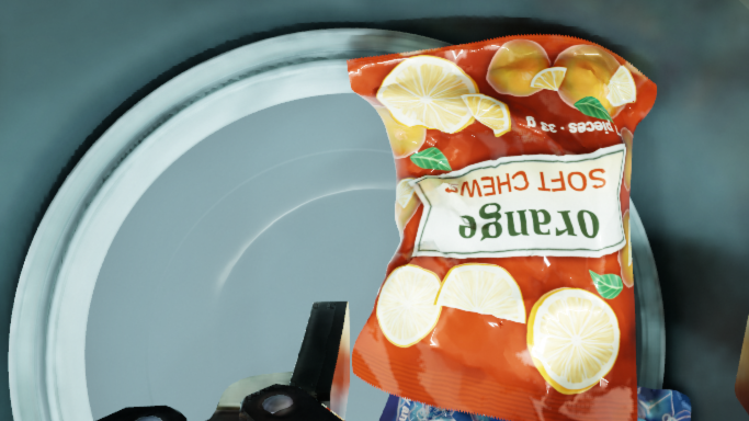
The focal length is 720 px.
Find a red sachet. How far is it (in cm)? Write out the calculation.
Position in the image: (523, 196)
Edges: (482, 415), (504, 37)
Span in the image = sqrt((504 - 482)^2 + (415 - 37)^2) = 379 px
Real span: about 12.1 cm
Depth = focal length * real span / span in the image = 720 * 12.1 / 379 = 23.0 cm
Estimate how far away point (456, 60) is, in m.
0.230
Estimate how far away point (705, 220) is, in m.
0.244
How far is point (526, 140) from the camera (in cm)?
22.6
